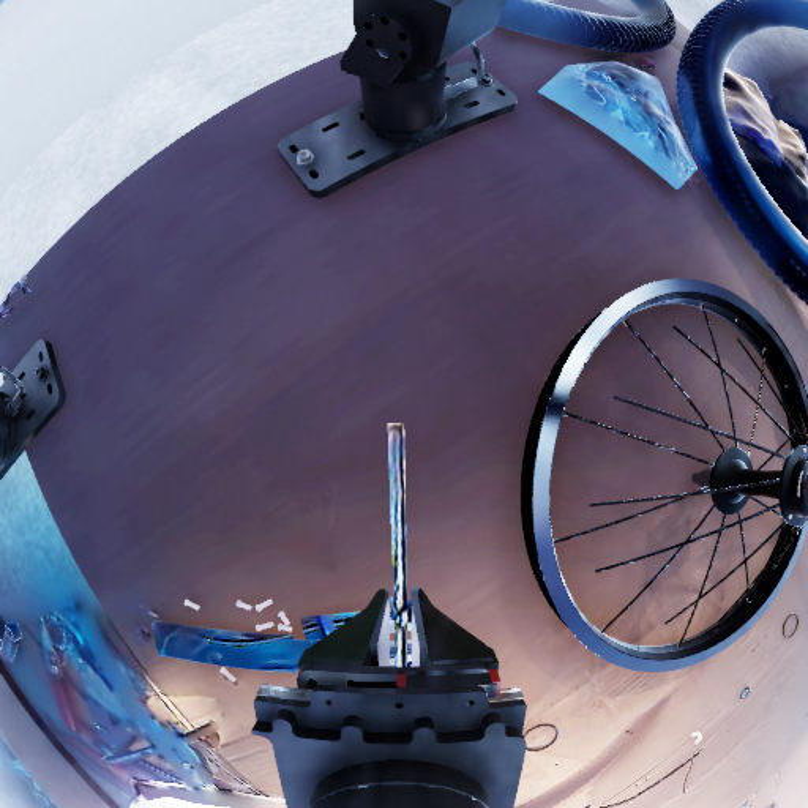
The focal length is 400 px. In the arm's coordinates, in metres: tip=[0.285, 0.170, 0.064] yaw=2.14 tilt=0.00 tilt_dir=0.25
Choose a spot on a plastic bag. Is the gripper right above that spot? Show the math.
Plastic bag: pixel (630, 117)
Where the gripper would land: (402, 575)
Gap right in the image ≈ 0.209 m
Gap up in the image ≈ 0.370 m
Image right, in the arm's axes = (cos(yaw), sin(yaw)) = (cos(2.14), sin(2.14)) = (-0.539, 0.842)
Image up, in the arm's axes = (-sin(yaw), cos(yaw)) = (-0.842, -0.539)
Move = gap right * image right + gap up * image up = 0.209 * (-0.539, 0.842) + 0.370 * (-0.842, -0.539) = (-0.424, -0.023) m
Target = tip + move = (0.285, 0.170) + (-0.424, -0.023) = (-0.139, 0.147) m
Distance to move = sqrt((-0.424)^2 + (-0.023)^2) = 0.425 m
Lined up (within 0.02 m)? 0.425 >= 0.02, so no
